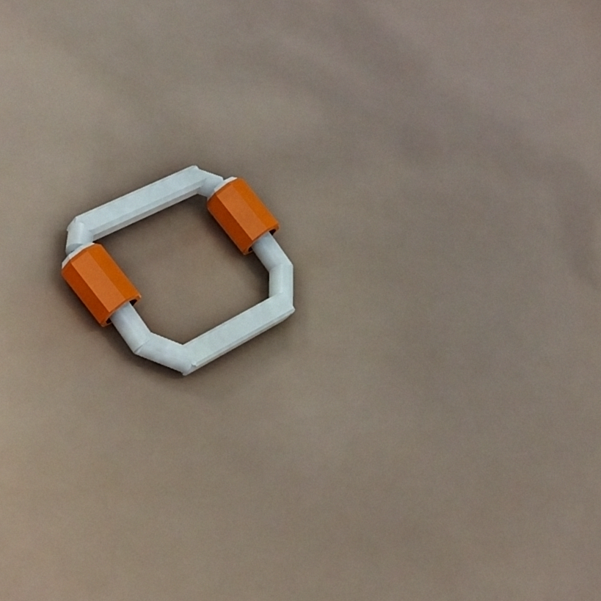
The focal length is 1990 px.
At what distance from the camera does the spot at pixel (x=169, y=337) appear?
Around 0.398 meters
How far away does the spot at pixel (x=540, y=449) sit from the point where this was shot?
Around 0.441 meters
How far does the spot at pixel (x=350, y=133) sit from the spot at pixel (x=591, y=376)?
Around 0.080 meters
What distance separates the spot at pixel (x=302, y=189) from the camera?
Around 0.447 meters
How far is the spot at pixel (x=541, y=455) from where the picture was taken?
Around 0.440 meters
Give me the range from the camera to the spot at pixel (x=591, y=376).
Around 0.466 meters
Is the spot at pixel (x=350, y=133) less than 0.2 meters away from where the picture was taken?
Nope
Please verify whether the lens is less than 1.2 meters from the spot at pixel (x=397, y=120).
Yep
